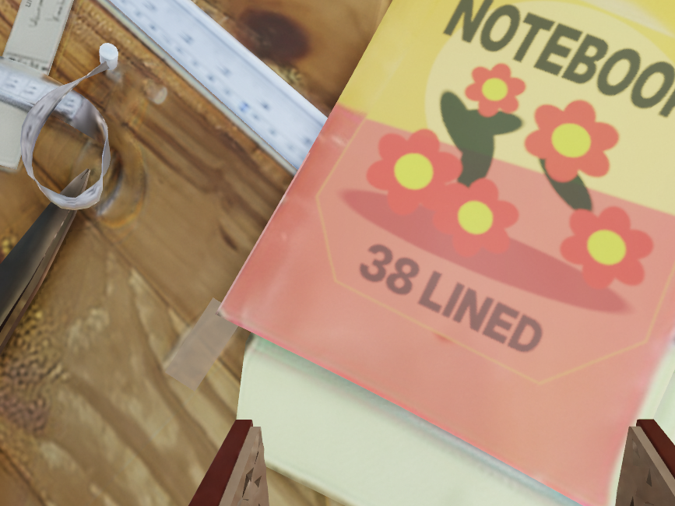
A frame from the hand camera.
the notebook at pixel (x=566, y=289) depth along approach from the fingertips = 9.3 cm
the grey written tag at pixel (x=28, y=42) forward offset from the gripper tips along the gripper's axis = 19.2 cm
jaws-to-long ruler at pixel (x=277, y=127) translation = 6.1 cm left; 5.4 cm up; 15.2 cm forward
the notebook at pixel (x=566, y=289) lateral side vs the fingertips = right
